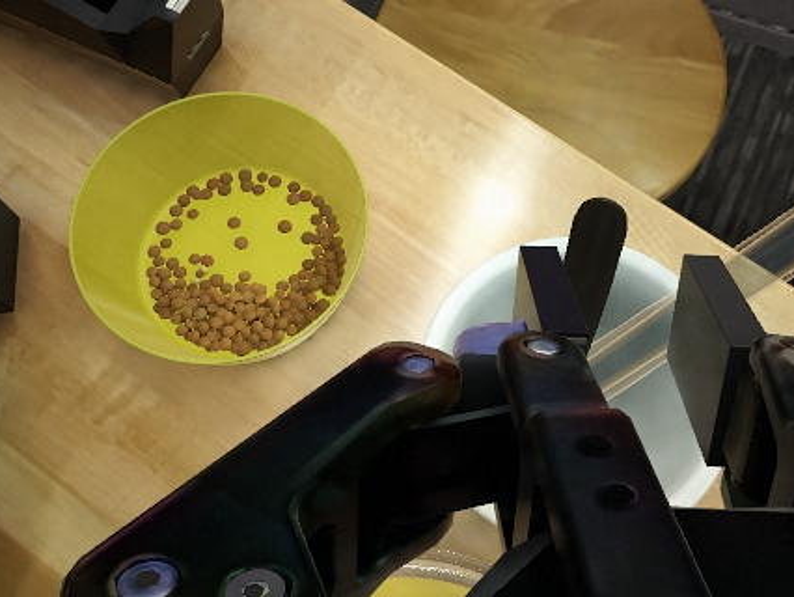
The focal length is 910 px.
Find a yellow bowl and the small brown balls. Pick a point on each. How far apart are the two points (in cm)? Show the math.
Yellow bowl: at (204, 148), depth ~ 40.8 cm
Small brown balls: at (293, 189), depth ~ 41.8 cm
Difference across the image ~ 4.2 cm
Depth difference = 41.8 - 40.8 = 1.0 cm
Distance = sqrt(difference across the image**2 + depth difference**2) = sqrt(4.2**2 + 1.0**2) = 4.3 cm
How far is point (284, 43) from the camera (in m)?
0.451
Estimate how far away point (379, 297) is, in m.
0.407
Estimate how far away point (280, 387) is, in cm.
39.2
